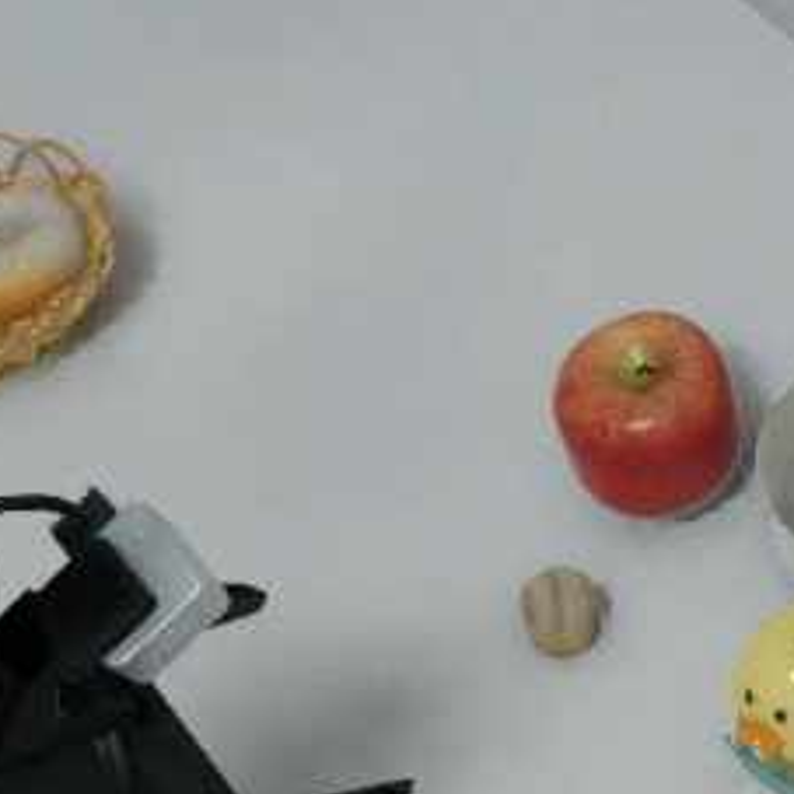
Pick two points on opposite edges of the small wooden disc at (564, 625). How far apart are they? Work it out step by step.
Actual span ≈ 3.7 cm
Opposite edges: (550, 570), (572, 657)
Apparent span = √((572 − 550)² + (657 − 570)²) = 90 px
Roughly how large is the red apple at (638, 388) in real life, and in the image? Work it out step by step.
Actual span ≈ 8.4 cm
Opposite edges: (615, 318), (680, 513)
Apparent span = √((680 − 615)² + (513 − 318)²) = 206 px
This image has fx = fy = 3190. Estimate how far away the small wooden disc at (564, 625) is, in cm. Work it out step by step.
Depth = focal length × actual span ÷ apparent span = 3190 × 3.7 ÷ 90 = 131.1 cm
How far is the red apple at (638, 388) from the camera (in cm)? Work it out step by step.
Depth = focal length × actual span ÷ apparent span = 3190 × 8.4 ÷ 206 = 130.1 cm
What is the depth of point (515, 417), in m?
1.37
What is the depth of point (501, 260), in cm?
141.3
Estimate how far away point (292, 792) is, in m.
1.29
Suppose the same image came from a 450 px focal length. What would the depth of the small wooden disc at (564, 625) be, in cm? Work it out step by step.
Depth = focal length × actual span ÷ apparent span = 450 × 3.7 ÷ 90 = 18.5 cm
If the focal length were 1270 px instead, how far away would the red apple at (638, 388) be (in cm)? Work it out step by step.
Depth = focal length × actual span ÷ apparent span = 1270 × 8.4 ÷ 206 = 51.8 cm
